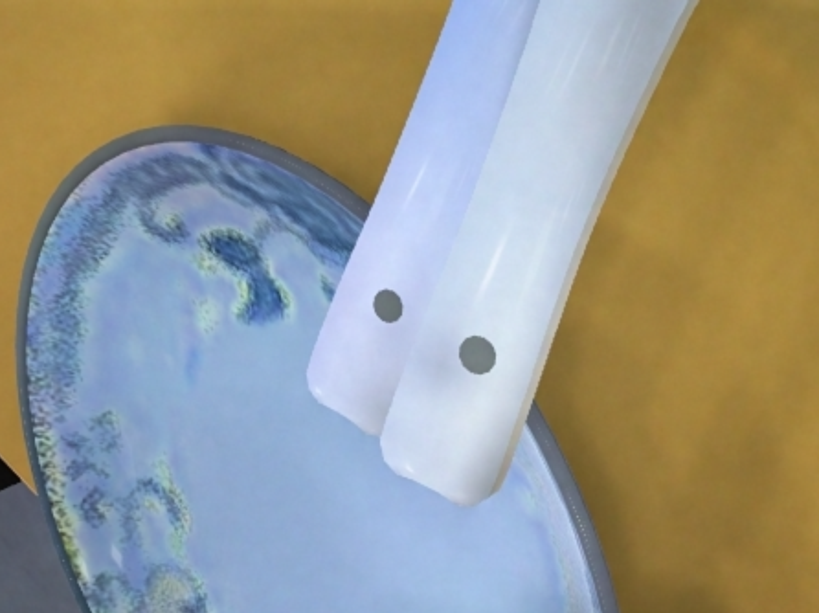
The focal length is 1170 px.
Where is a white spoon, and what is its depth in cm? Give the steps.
Location: (469, 364)
Endpoints: (468, 208), (583, 254)
Size in the image = √((583 - 468)² + (254 - 208)²) = 124 px
True size ≈ 1.3 cm
Depth = focal length × true size / size in the image = 1170 × 1.3 / 124 = 12.3 cm
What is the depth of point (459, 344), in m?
0.13
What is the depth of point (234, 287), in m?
0.23
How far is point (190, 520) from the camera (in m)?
0.27
